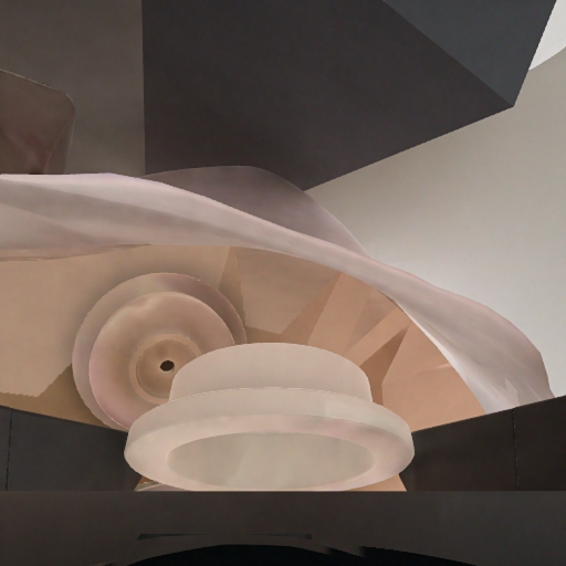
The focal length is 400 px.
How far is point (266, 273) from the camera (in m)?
0.194
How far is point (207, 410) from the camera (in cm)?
7.6
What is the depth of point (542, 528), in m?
0.016
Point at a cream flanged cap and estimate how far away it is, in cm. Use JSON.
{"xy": [255, 412], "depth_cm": 7.4}
